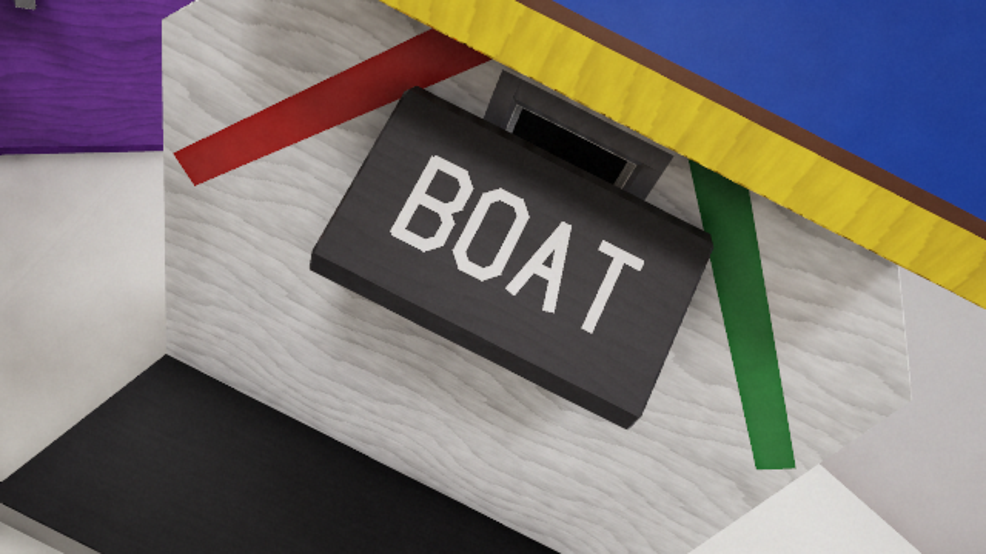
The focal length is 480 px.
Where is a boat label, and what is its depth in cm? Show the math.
Location: (416, 210)
Endpoints: (355, 174), (676, 335)
Span in the image = sqrt((676 - 355)^2 + (335 - 174)^2) = 359 px
Real span: about 6.5 cm
Depth = focal length * real span / span in the image = 480 * 6.5 / 359 = 8.7 cm
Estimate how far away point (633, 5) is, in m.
0.062
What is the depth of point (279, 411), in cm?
16.5
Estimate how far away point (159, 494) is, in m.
0.133
